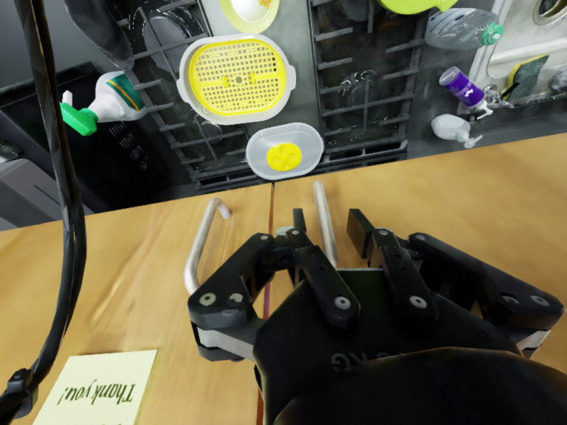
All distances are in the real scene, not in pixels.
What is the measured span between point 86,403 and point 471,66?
98.4cm

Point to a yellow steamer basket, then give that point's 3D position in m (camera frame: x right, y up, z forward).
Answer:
(195, 80), at (-0.218, 0.325, 0.516)

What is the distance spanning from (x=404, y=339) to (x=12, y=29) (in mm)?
1020

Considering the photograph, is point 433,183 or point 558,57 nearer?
point 433,183

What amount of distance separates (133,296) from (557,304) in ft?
0.873

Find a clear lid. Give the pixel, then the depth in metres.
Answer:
(266, 142), 0.614 metres

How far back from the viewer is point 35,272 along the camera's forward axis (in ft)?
0.805

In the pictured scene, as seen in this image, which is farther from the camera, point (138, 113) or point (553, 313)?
point (138, 113)

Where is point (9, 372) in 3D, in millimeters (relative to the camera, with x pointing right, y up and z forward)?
(-218, -127, 166)

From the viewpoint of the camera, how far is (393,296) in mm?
77

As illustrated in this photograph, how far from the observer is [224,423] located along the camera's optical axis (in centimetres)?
11.8

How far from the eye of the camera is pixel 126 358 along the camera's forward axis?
15.2 cm

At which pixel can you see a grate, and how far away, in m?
[423,18], 0.471 m

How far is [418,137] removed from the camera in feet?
2.477

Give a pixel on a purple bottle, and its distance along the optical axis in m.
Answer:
[461,84], 0.591 m

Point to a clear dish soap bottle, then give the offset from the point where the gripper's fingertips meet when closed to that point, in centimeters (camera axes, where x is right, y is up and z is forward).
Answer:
(447, 35), offset (32.0, 38.8, 28.1)

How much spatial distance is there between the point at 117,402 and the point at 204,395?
5.9 cm

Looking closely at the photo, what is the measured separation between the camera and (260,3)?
0.435 m

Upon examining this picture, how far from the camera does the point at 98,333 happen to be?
17.3 centimetres

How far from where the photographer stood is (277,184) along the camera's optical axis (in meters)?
0.264

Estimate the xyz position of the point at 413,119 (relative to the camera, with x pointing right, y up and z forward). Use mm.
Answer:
(443, 315, 710)

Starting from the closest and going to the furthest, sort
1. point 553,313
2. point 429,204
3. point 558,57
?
point 553,313
point 429,204
point 558,57
